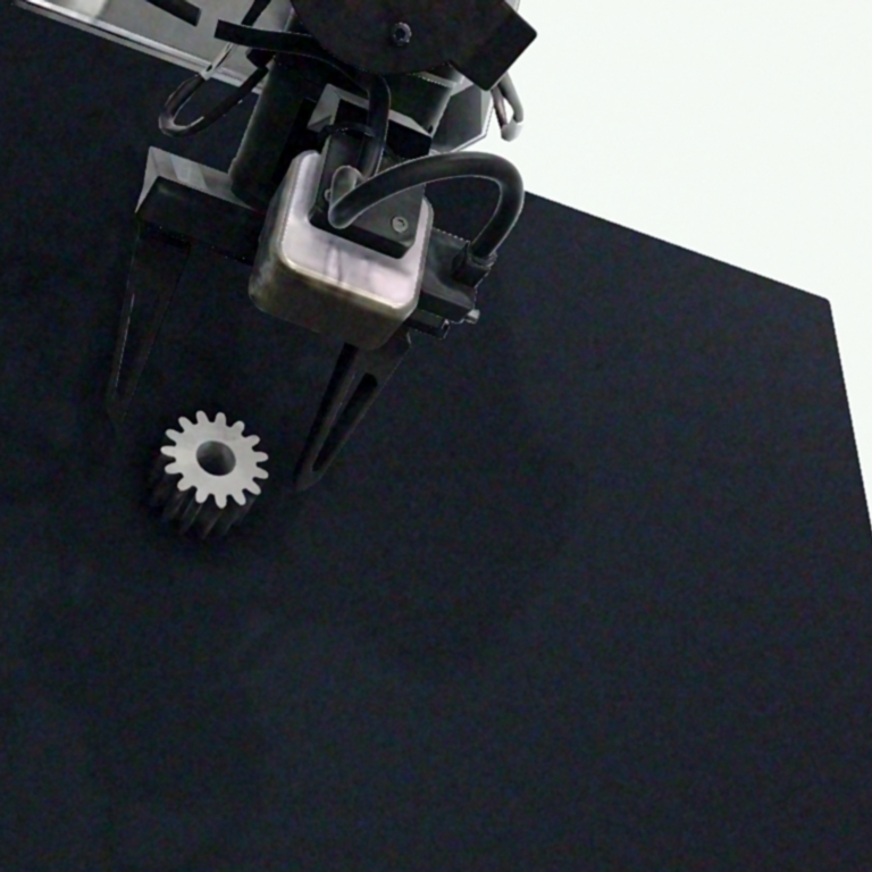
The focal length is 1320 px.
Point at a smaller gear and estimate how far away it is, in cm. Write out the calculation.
Pixel: (226, 486)
Edges: (178, 531), (230, 427)
Span in the image = √((230 − 178)² + (531 − 427)²) = 116 px
Real span ≈ 4.4 cm
Depth = focal length × real span ÷ span in the image = 1320 × 4.4 ÷ 116 = 50.1 cm
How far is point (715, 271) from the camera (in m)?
0.706
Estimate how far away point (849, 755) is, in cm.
56.5
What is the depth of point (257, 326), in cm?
56.6
